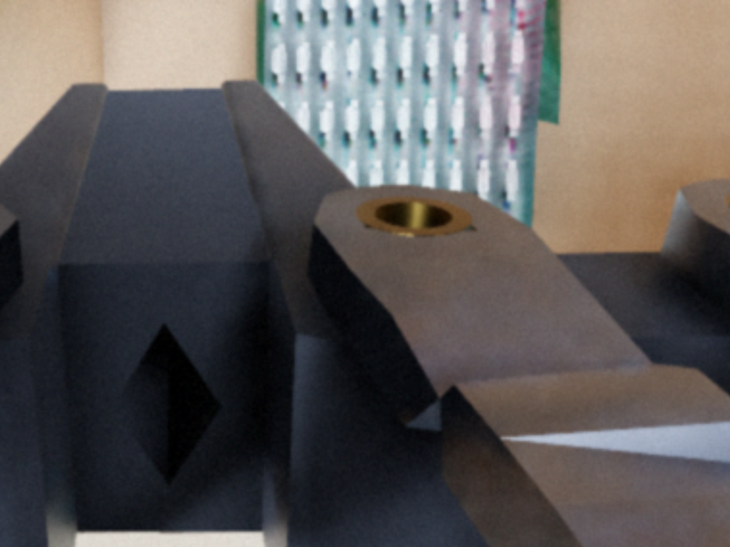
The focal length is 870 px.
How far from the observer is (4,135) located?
0.26 meters

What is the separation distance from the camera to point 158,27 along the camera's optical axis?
0.32 meters

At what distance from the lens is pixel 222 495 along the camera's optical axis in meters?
0.06

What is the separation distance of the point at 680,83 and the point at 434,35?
8.2 cm

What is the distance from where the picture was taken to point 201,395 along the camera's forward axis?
0.06m

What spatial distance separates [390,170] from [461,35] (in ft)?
0.14

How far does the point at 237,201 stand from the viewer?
2.59 inches

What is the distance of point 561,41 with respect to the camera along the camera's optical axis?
0.985ft

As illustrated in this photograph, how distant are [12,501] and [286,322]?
0.71 inches

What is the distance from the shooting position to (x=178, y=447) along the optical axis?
6.3 cm

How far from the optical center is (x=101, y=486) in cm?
6.0

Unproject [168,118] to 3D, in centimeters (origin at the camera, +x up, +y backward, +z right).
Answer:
(1.6, -8.9, -2.0)

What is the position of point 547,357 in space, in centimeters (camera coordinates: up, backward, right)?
(-0.3, -3.7, 0.7)

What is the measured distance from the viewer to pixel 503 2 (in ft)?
0.86

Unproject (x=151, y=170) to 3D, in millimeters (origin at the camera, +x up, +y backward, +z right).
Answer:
(9, -72, -18)
